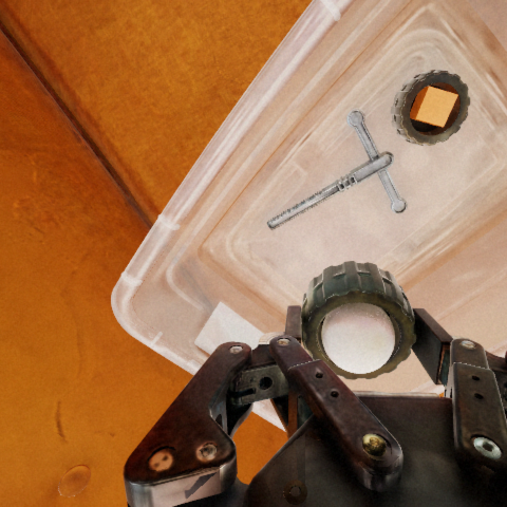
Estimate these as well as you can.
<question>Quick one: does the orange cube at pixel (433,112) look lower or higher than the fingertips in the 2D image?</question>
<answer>higher</answer>
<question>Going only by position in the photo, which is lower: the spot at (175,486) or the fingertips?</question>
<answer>the spot at (175,486)</answer>
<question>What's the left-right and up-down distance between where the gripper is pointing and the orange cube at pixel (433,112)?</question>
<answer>8.1 cm to the right, 13.5 cm up</answer>
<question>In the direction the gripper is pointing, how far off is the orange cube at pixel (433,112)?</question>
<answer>around 11.3 cm</answer>
